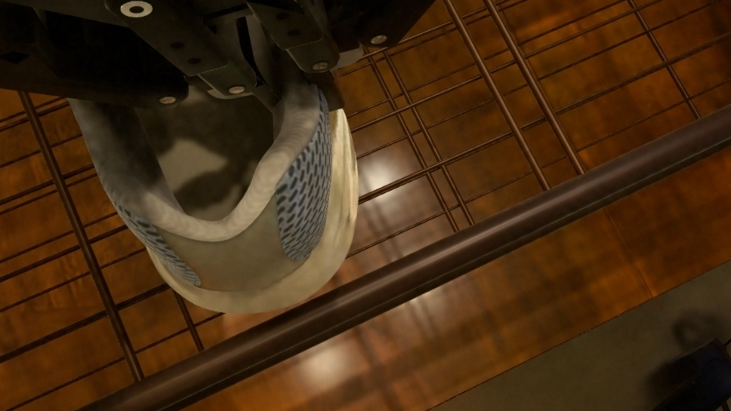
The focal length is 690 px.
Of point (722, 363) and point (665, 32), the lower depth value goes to point (665, 32).
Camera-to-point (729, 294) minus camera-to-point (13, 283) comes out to 85.0 centimetres.
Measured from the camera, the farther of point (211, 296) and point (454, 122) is point (454, 122).
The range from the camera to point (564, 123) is 65.4 centimetres.
